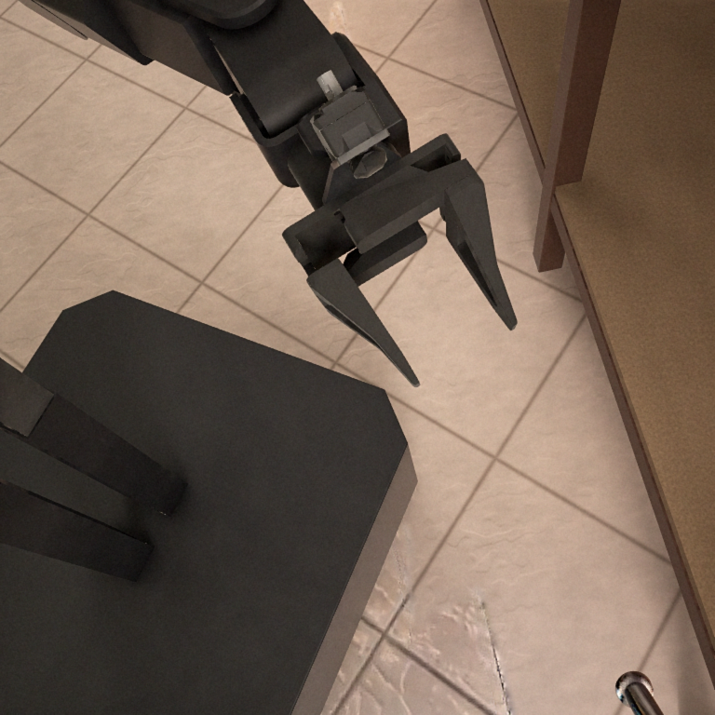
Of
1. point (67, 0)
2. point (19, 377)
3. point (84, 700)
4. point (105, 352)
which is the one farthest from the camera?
point (105, 352)

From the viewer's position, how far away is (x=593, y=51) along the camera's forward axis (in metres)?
0.87

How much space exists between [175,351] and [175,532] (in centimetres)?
27.5

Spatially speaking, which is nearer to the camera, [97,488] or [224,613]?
[224,613]

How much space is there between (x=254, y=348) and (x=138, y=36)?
607 millimetres

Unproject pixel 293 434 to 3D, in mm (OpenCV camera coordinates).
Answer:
(-90, 108, 1004)

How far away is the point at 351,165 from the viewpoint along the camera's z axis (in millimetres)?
314

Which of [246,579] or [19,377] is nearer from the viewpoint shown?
[19,377]

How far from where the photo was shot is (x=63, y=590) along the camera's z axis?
95.9cm

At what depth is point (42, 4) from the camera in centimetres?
52.0

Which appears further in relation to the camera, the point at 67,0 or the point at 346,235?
the point at 67,0

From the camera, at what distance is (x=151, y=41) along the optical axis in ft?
1.61

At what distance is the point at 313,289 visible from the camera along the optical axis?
36.5 cm

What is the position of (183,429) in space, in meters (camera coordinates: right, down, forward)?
(-0.252, 0.105, 1.032)

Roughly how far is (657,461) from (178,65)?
2.411 feet

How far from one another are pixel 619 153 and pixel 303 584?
2.616 ft

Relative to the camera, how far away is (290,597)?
913 millimetres

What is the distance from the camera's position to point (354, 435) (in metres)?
0.99

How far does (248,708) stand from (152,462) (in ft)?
1.06

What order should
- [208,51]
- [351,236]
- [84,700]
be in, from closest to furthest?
[351,236], [208,51], [84,700]

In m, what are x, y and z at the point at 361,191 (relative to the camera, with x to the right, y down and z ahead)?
(0.002, -0.086, 0.368)

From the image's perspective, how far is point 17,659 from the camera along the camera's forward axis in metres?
0.93

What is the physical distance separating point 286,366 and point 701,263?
612 millimetres
